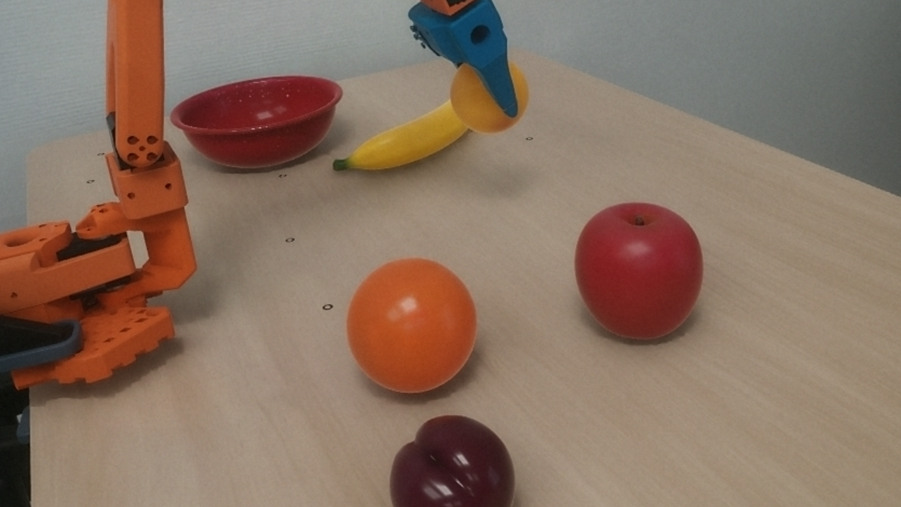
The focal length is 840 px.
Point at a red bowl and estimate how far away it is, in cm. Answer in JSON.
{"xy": [304, 107], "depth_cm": 88.0}
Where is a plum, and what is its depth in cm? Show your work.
Pixel: (447, 490)
Opposite edges: (390, 473), (514, 473)
Apparent size = 514 - 390 = 124 px
Actual size ~ 5.3 cm
Depth = focal length * actual size / apparent size = 840 * 5.3 / 124 = 35.9 cm
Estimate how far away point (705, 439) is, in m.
0.416
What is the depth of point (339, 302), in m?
0.560
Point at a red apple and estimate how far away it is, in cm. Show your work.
Pixel: (661, 275)
Opposite edges: (638, 201), (638, 338)
Apparent size = 338 - 201 = 137 px
Actual size ~ 8.0 cm
Depth = focal length * actual size / apparent size = 840 * 8.0 / 137 = 49.1 cm
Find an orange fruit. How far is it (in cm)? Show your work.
Pixel: (413, 332)
Opposite edges: (411, 258), (411, 392)
Apparent size = 392 - 258 = 134 px
Actual size ~ 7.1 cm
Depth = focal length * actual size / apparent size = 840 * 7.1 / 134 = 44.5 cm
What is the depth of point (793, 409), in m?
0.431
